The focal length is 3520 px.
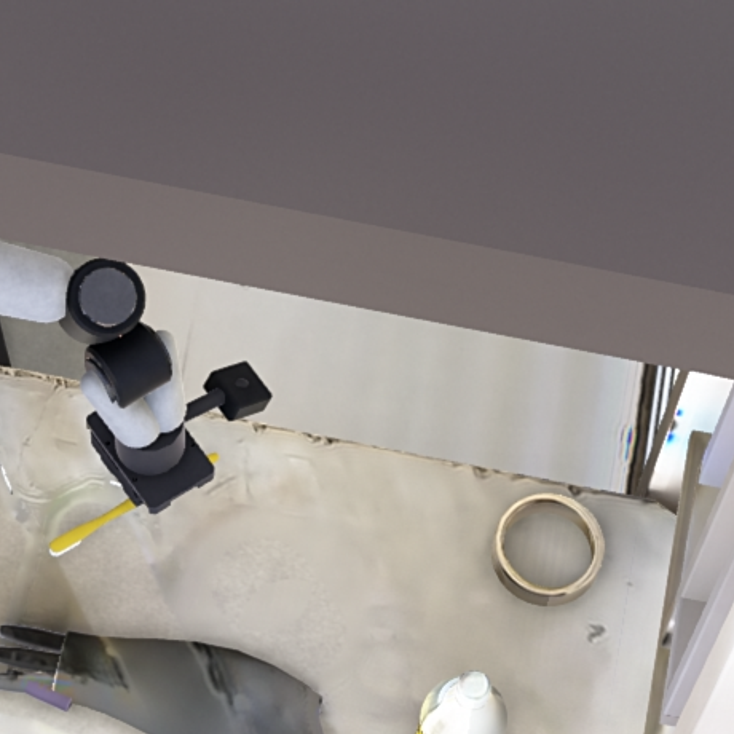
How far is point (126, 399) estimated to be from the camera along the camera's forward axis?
280.8cm

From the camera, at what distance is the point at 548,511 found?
3.040 m

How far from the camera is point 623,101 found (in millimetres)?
1136

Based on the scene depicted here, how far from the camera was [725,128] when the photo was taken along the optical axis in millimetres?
1135

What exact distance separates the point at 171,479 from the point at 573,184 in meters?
1.789

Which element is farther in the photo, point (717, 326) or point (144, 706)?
point (144, 706)

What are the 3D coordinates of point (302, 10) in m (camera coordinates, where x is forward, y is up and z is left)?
(1.142, 0.116, 0.021)

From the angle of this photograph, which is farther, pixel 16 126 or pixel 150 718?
pixel 150 718

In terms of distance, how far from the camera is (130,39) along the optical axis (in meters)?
1.133

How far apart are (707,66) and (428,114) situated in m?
0.094

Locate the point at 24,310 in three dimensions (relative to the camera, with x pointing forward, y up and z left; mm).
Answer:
(2769, 44, 269)

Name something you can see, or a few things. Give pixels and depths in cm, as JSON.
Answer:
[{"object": "dark grey glove", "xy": [200, 718], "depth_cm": 291.9}, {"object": "yellow stick", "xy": [78, 535], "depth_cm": 296.0}, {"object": "tape roll", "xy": [514, 580], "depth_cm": 298.8}]

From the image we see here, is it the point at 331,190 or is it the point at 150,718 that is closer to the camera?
the point at 331,190

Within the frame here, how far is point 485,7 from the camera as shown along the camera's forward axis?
3.765 feet

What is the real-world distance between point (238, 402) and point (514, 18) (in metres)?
1.771

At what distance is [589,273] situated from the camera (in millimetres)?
1114

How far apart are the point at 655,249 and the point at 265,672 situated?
6.107ft

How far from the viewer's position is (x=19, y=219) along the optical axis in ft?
3.776
